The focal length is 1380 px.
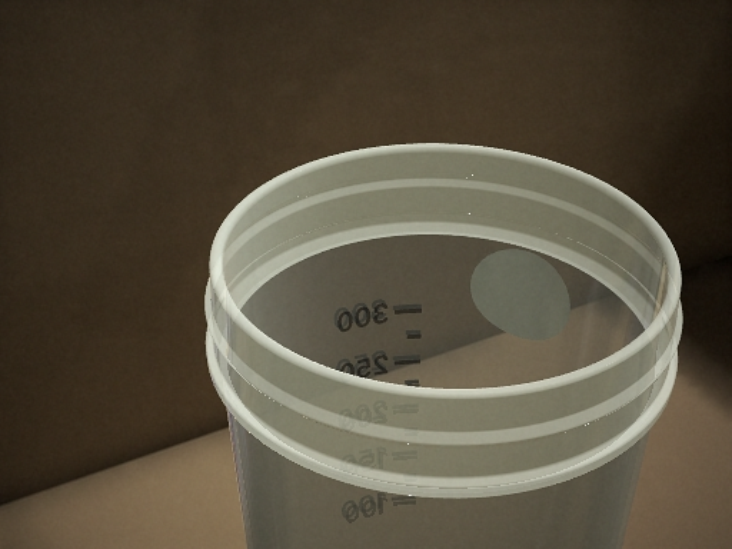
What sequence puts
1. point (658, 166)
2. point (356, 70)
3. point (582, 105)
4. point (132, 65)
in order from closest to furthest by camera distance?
1. point (132, 65)
2. point (356, 70)
3. point (582, 105)
4. point (658, 166)

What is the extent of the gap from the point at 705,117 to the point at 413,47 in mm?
128

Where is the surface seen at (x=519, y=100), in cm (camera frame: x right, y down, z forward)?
(4.7, -5.3, 42.1)

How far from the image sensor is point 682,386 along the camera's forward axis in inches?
17.50

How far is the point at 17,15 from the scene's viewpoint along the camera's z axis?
1.072 ft

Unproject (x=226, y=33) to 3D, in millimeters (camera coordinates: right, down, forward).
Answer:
(-36, -62, 358)

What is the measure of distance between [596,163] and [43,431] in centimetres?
19.5

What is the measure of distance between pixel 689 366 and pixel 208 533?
0.558 ft

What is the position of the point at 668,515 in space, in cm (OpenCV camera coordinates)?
(8.6, 6.9, 39.4)

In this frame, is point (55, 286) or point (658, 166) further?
point (658, 166)

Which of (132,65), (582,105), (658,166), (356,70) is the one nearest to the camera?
(132,65)

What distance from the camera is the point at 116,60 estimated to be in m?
0.346

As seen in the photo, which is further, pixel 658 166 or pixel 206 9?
pixel 658 166

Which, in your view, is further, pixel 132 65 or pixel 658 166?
pixel 658 166

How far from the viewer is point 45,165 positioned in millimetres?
350

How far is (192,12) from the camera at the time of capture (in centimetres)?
35.0

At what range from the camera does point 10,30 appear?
32.8 centimetres

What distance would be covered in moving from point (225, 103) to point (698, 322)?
0.196m

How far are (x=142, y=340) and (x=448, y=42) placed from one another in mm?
122

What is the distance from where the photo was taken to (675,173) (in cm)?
47.3

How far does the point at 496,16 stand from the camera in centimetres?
40.0

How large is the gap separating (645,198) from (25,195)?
0.717 feet

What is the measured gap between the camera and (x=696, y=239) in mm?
497
